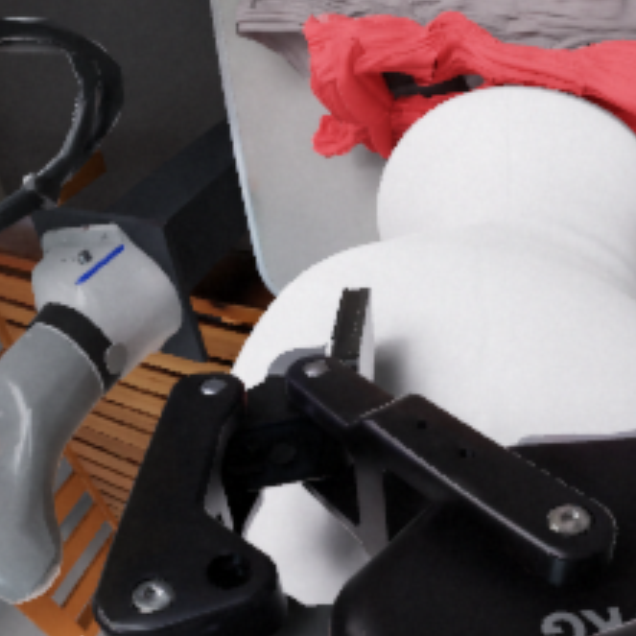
Please give distance of the point at (366, 35) from the point at (153, 412).
(A) 485.0 centimetres
(B) 116.4 centimetres
(C) 237.6 centimetres
(D) 989.9 centimetres
B
Please give distance of the point at (490, 12) from the point at (257, 433).
(A) 37.2 centimetres
(B) 77.1 centimetres
A
Please give distance of the point at (105, 38) from the point at (444, 496).
(A) 1506.9 centimetres
(B) 719.6 centimetres
(C) 343.7 centimetres
(D) 164.1 centimetres
D
Report the depth value at the point at (105, 38).
(A) 479.0 centimetres
(B) 263.4 centimetres
(C) 144.9 centimetres
C
Of the point at (444, 496) and the point at (366, 35), is the latter farther from the camera?
(A) No
(B) Yes
B
Does the point at (257, 433) or the point at (61, 110) sit farther from the camera?
(A) the point at (61, 110)
(B) the point at (257, 433)
A
What's the depth to the point at (153, 412)?
(A) 139.9 centimetres
(B) 225.8 centimetres
A
